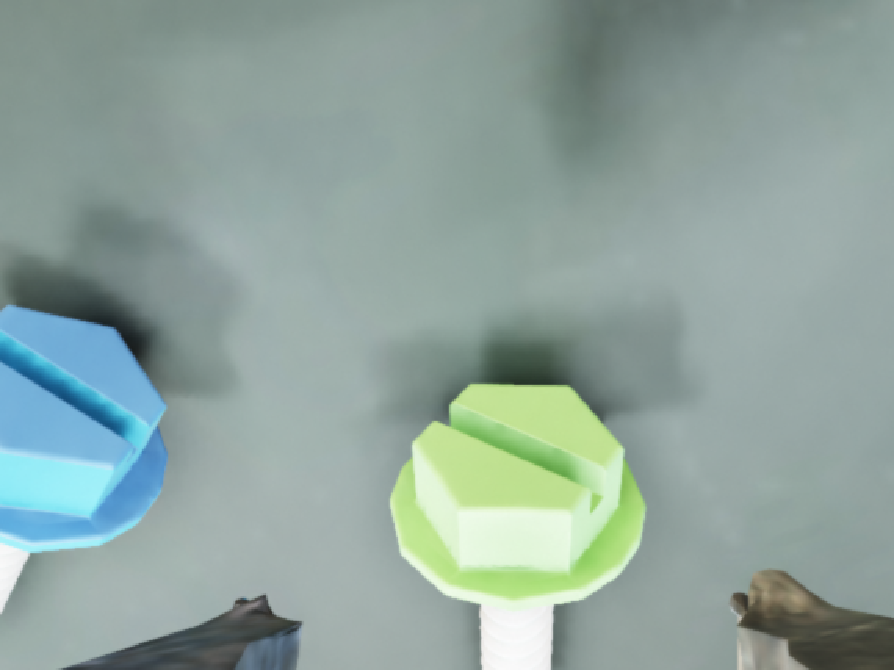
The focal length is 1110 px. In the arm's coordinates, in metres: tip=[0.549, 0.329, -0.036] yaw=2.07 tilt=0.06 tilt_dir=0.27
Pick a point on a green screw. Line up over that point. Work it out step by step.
Green screw: at (514, 464)
Where the gripper would land: (513, 403)
Offset right in the image ≈ 0.001 m
Offset up in the image ≈ -0.003 m
Image right, in the arm's axes = (cos(yaw), sin(yaw)) = (cos(2.07), sin(2.07)) = (-0.479, 0.878)
Image up, in the arm's axes = (-sin(yaw), cos(yaw)) = (-0.878, -0.479)
Move = offset right × image right + offset up × image up = 0.001 × (-0.479, 0.878) + (-0.003) × (-0.878, -0.479) = (0.002, 0.002) m
Goal = tip + move = (0.549, 0.329) + (0.002, 0.002) = (0.551, 0.331) m
Distance to move = √(0.002² + 0.002²) = 0.003 m
Lined up to begin with (within 0.02 m)? 0.003 < 0.02, so yes
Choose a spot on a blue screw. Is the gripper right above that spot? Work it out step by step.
Blue screw: at (33, 395)
Where the gripper would land: (513, 403)
Offset right in the image ≈ -0.059 m
Offset up in the image ≈ 0.006 m
Image right, in the arm's axes = (cos(yaw), sin(yaw)) = (cos(2.07), sin(2.07)) = (-0.479, 0.878)
Image up, in the arm's axes = (-sin(yaw), cos(yaw)) = (-0.878, -0.479)
Move = offset right × image right + offset up × image up = -0.059 × (-0.479, 0.878) + 0.006 × (-0.878, -0.479) = (0.023, -0.055) m
Goal = tip + move = (0.549, 0.329) + (0.023, -0.055) = (0.572, 0.274) m
Distance to move = √(0.023² + (-0.055)²) = 0.060 m
Lined up (within 0.02 m)? 0.060 ≥ 0.02, so no
